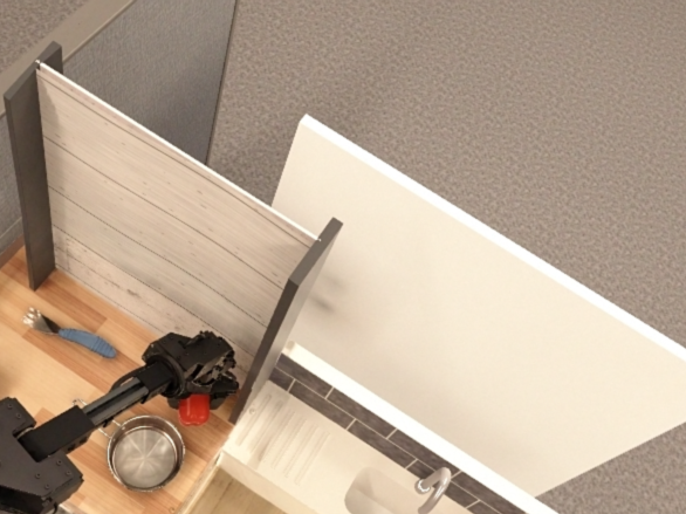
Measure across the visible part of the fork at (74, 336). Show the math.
Actual span ≈ 13.1 cm
Edges: (29, 317), (115, 353)
Span in pixels = √((115 - 29)² + (353 - 317)²) = 93 px
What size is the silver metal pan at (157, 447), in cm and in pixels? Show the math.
Actual span ≈ 9.8 cm
Edges: (107, 463), (183, 441)
Span in pixels = √((183 - 107)² + (463 - 441)²) = 79 px
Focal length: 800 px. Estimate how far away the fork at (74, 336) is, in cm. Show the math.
Distance = focal length · actual span / span in pixels = 800 · 13.1 / 93 = 112.7 cm
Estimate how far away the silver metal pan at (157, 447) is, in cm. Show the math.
Distance = focal length · actual span / span in pixels = 800 · 9.8 / 79 = 99.2 cm
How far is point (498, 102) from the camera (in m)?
2.341
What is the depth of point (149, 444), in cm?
104.5
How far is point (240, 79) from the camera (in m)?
2.173
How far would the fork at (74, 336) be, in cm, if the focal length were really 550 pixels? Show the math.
Distance = focal length · actual span / span in pixels = 550 · 13.1 / 93 = 77.5 cm
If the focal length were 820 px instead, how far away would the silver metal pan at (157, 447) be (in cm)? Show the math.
Distance = focal length · actual span / span in pixels = 820 · 9.8 / 79 = 101.7 cm
